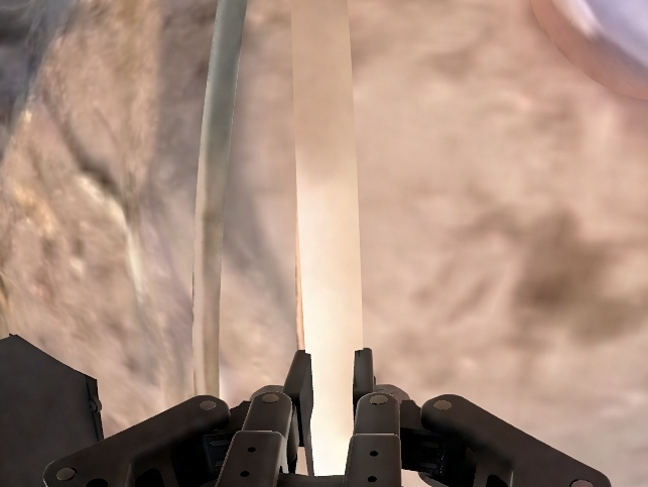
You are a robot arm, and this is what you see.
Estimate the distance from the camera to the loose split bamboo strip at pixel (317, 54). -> 14.4 cm
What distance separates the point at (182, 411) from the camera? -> 11.2 cm
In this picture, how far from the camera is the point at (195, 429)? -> 10.7 cm
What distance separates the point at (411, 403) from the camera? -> 12.1 cm
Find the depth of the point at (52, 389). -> 30.6 cm
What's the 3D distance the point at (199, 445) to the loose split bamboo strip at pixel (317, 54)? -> 13.8 cm
